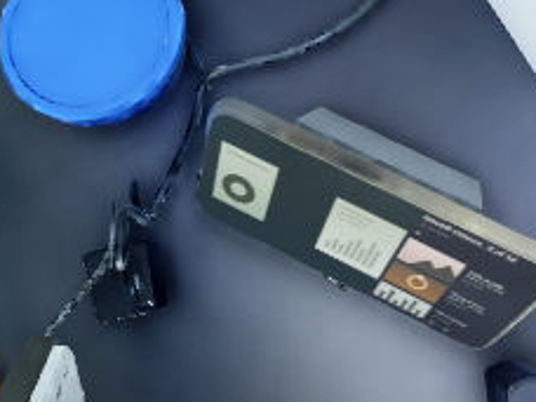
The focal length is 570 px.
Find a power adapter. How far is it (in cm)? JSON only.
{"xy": [142, 273], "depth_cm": 28.8}
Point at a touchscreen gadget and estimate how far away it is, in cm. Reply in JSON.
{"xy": [323, 203], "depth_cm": 25.2}
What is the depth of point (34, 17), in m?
0.297
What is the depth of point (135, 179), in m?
0.312
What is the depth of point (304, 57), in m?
0.314
